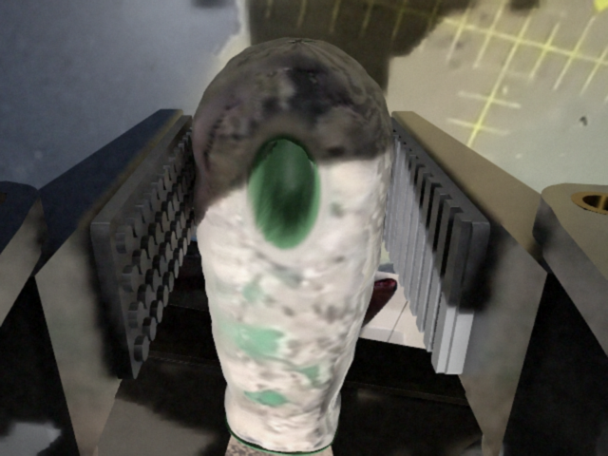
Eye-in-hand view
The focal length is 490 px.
How far is the putty knife seen at (275, 177) from me, looking through this camera in inches? Reply in plain English.
From where the picture was taken, the putty knife seen at (275, 177) is about 3.6in away.
Can you tell me whether pixel (414, 219) or pixel (197, 321) is closer to the camera? Reply in plain English.
Between pixel (197, 321) and pixel (414, 219), the nearer to the camera turns out to be pixel (414, 219).
whats closer to the camera pixel (246, 405) or pixel (391, 207)
Reply in plain English.
From the camera's viewpoint, the closer of pixel (246, 405) and pixel (391, 207) is pixel (391, 207).
Distance of pixel (167, 146) from the lens in inches? Reply in plain English.
Pixel (167, 146) sits 3.1in from the camera.
